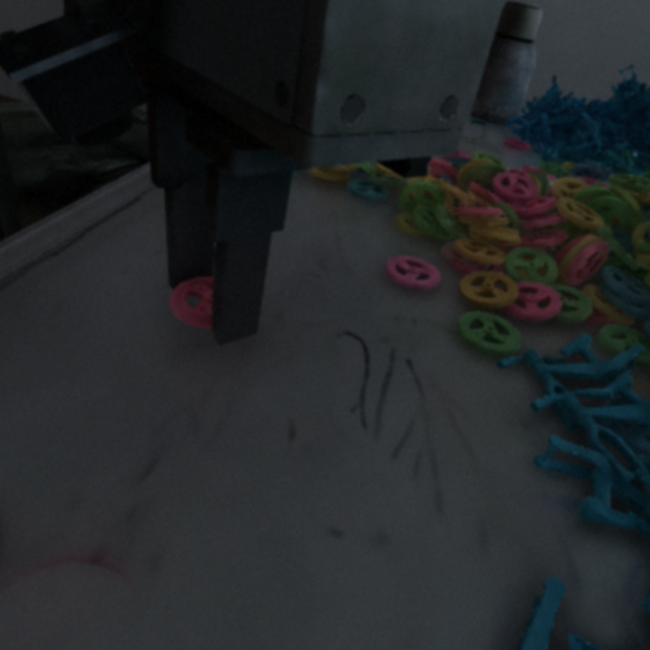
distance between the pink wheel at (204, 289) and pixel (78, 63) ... 10 cm
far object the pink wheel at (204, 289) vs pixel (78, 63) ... The pink wheel at (204, 289)
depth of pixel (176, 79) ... 12 cm
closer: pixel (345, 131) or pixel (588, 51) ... Pixel (345, 131)
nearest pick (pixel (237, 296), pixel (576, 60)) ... Pixel (237, 296)
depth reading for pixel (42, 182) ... 118 cm
